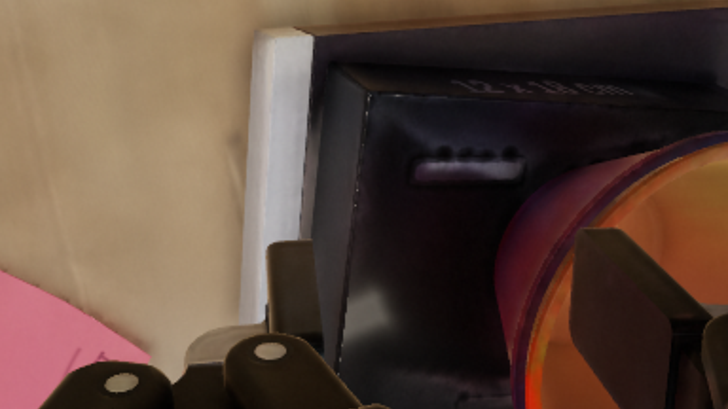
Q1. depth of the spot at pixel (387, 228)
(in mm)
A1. Approximately 306 mm.

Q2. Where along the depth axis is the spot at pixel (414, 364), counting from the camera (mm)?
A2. Approximately 330 mm.

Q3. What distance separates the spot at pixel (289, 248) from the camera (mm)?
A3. Approximately 156 mm.

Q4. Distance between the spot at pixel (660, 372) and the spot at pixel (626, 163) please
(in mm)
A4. Approximately 156 mm.

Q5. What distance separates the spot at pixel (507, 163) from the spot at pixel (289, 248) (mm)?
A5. Approximately 172 mm.

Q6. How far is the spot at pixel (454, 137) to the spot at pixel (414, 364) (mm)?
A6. Approximately 81 mm.

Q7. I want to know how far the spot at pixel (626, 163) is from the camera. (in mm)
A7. Approximately 285 mm.

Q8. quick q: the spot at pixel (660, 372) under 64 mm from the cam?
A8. Nope.

